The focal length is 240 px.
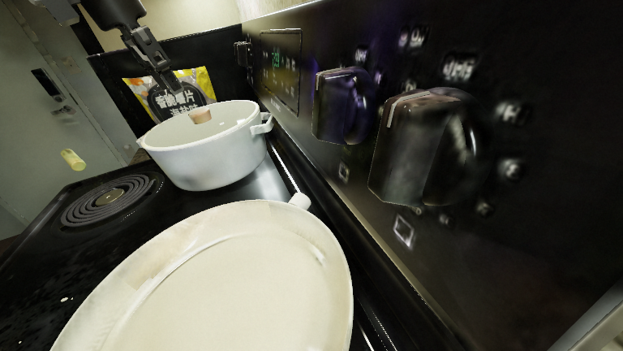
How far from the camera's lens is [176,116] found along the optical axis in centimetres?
58.7

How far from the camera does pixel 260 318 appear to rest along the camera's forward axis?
0.848 feet

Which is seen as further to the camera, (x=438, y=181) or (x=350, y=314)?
(x=350, y=314)

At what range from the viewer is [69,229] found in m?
0.51

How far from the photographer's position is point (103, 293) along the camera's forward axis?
0.908 ft

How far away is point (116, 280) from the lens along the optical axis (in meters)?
0.29

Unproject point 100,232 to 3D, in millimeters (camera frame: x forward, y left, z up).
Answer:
(465, 405, -110)

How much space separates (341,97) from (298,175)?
32.8 cm

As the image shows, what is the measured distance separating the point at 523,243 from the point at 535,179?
2.2 centimetres

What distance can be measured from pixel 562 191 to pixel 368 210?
10.4cm

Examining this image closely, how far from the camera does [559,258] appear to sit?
0.235ft

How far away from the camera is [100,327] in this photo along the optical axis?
265 mm

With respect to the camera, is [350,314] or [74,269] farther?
[74,269]

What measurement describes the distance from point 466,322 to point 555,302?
0.129 ft

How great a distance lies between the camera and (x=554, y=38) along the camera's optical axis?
67mm

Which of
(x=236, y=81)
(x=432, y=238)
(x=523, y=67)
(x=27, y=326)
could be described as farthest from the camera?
(x=236, y=81)

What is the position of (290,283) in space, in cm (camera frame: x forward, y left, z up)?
(28.6, 2.4, -12.8)
